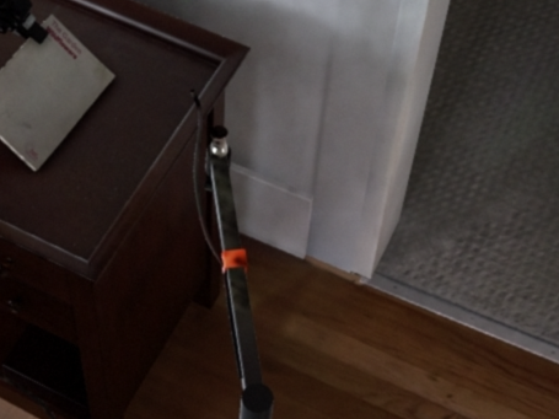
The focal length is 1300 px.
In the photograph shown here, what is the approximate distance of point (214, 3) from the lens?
77.53 inches

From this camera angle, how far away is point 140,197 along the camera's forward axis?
167.2cm

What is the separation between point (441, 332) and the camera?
2359 millimetres

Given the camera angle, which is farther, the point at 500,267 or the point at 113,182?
the point at 500,267

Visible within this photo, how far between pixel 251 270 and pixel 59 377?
1.516ft

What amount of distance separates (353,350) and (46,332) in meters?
0.551

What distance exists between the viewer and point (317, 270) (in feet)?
7.925

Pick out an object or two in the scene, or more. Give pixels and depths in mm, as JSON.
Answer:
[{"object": "book", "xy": [33, 117], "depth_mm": 1718}]

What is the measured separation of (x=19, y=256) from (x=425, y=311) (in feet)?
2.993

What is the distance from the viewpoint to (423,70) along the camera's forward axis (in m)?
1.983

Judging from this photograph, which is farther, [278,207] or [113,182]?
[278,207]

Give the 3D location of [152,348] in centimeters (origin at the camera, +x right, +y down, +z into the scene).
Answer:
(-20.6, 22.6, 212.7)

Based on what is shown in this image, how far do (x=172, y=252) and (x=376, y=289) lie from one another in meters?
0.531

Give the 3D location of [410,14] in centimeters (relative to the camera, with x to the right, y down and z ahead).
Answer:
(18.2, -27.1, 180.7)

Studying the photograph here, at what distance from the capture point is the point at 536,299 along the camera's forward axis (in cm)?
240.0

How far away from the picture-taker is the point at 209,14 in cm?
199.5

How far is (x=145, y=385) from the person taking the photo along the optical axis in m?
2.271
